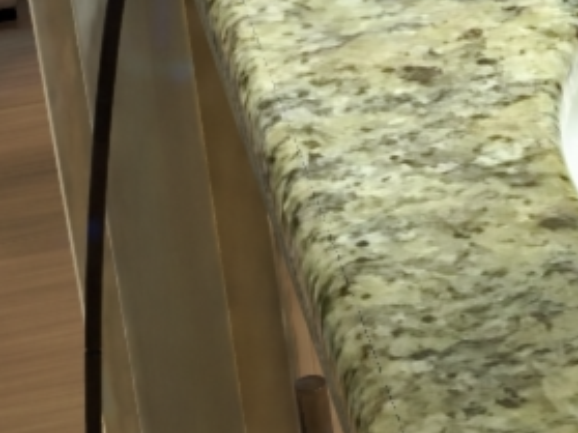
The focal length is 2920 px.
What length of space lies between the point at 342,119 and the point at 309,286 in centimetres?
10.8

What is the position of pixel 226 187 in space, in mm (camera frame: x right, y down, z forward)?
(-31, -14, 1461)

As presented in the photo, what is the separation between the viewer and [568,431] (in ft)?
2.735

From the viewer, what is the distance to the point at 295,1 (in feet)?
3.714

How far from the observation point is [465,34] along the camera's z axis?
3.562ft

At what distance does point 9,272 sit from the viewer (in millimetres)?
2748

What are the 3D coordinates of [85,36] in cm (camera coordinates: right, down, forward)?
(-9.7, -8.6, 140.2)

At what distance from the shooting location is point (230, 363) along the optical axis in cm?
149.3

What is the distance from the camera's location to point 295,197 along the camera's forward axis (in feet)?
3.245

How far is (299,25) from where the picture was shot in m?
1.110

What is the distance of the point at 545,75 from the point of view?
3.431 ft

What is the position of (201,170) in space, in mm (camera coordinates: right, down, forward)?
(-43, -22, 1443)

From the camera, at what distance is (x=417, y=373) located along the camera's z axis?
873 millimetres
